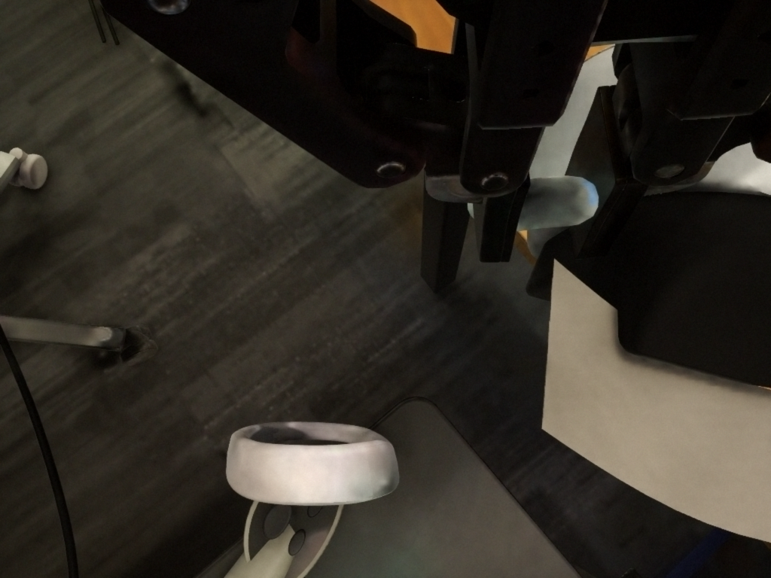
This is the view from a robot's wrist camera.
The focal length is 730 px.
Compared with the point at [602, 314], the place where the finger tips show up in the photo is higher.
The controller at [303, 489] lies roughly 0.230 m from the fingertips.
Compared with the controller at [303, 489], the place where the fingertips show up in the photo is higher.
